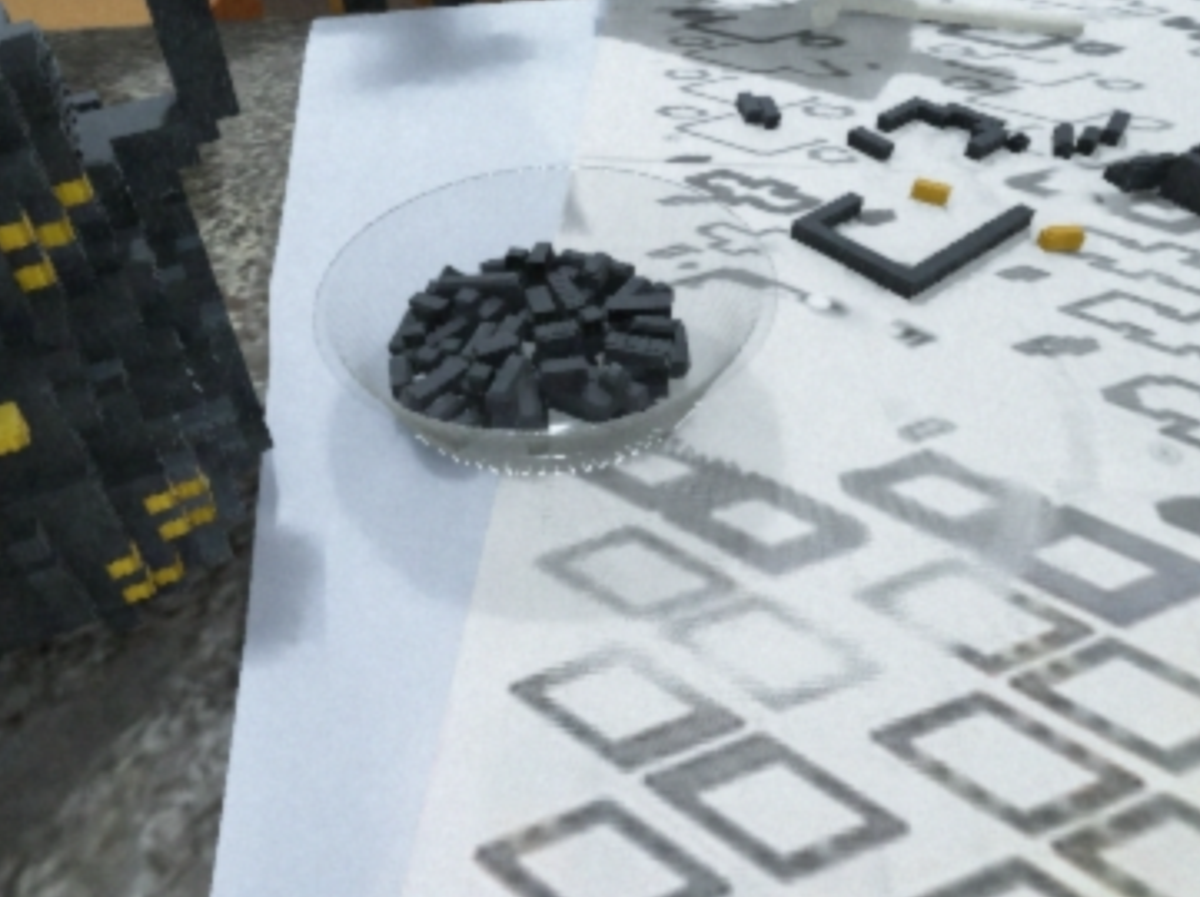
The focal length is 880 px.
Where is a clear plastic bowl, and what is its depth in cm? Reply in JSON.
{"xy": [400, 264], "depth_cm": 32.3}
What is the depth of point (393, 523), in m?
0.266
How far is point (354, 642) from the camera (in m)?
0.236
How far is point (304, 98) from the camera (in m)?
0.487
